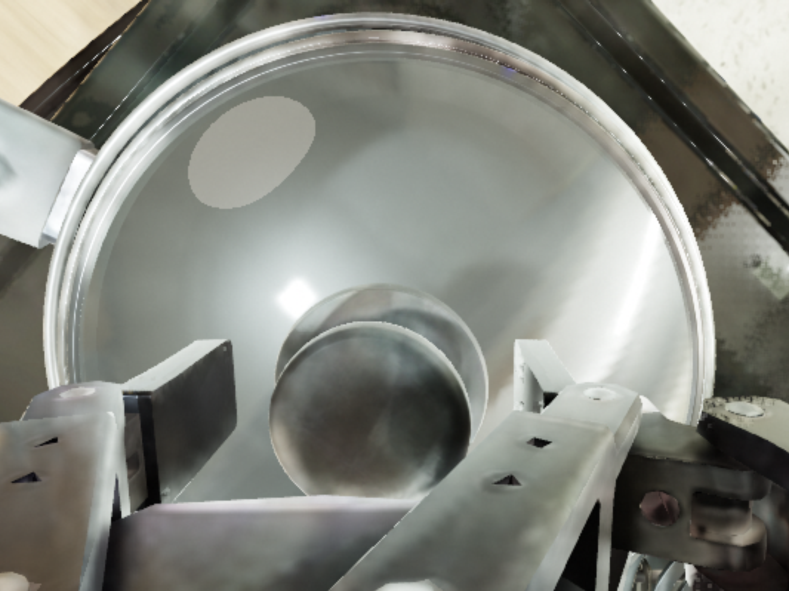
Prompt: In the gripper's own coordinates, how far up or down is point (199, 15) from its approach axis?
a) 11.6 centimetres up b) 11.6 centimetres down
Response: a)

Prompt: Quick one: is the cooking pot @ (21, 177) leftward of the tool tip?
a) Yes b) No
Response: a)

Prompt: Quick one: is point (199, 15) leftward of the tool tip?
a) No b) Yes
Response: b)

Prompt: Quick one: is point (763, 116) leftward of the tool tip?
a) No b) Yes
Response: a)

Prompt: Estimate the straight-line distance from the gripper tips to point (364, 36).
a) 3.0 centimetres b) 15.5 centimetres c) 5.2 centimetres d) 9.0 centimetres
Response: d)

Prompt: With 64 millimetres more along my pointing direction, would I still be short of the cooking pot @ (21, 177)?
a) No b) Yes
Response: a)

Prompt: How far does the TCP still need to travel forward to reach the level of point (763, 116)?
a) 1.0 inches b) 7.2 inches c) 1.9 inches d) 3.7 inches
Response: b)

